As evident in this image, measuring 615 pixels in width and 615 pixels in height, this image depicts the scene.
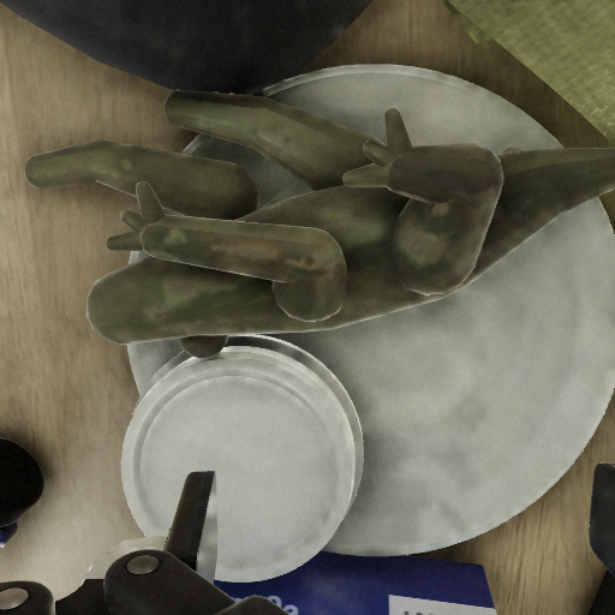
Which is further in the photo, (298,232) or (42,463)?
(42,463)

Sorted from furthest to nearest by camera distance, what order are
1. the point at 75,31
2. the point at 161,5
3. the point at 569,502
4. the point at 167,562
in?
the point at 569,502 > the point at 75,31 > the point at 161,5 > the point at 167,562

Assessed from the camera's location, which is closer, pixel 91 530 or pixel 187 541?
pixel 187 541

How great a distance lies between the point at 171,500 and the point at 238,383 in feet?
0.150

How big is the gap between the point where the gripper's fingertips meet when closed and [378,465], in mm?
81

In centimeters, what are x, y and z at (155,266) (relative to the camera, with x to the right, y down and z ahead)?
(-4.5, -1.2, 19.6)

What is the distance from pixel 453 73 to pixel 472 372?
103 millimetres

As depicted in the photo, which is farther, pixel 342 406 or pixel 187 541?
pixel 342 406

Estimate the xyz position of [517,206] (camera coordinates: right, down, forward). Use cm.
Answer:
(5.5, -2.7, 17.6)

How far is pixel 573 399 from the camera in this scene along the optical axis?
0.741 ft

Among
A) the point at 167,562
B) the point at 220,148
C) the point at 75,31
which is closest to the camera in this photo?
the point at 167,562

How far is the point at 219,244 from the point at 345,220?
1.38 inches

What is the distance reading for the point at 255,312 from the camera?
0.189 meters

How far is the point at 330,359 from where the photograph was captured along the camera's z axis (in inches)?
9.53

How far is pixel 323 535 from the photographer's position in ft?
0.705

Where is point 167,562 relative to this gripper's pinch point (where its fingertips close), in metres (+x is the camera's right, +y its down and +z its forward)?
(-0.044, -0.002, -0.061)

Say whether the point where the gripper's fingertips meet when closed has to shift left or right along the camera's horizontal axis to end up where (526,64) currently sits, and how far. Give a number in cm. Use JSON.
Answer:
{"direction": "right", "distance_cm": 3.9}

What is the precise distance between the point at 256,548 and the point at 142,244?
0.356ft

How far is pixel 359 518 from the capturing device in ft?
0.795

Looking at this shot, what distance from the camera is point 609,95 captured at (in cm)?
18.5

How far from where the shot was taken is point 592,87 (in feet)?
0.604

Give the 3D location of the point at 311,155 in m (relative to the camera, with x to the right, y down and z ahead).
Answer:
(0.001, -0.044, 0.193)

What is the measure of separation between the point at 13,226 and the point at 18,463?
8.9 cm

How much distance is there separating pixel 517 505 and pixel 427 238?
114 mm

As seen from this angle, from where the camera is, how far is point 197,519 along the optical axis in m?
0.125

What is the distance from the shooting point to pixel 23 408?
0.262 metres

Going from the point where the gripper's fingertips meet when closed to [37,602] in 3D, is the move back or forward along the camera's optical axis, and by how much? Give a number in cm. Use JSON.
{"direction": "back", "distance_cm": 6.9}
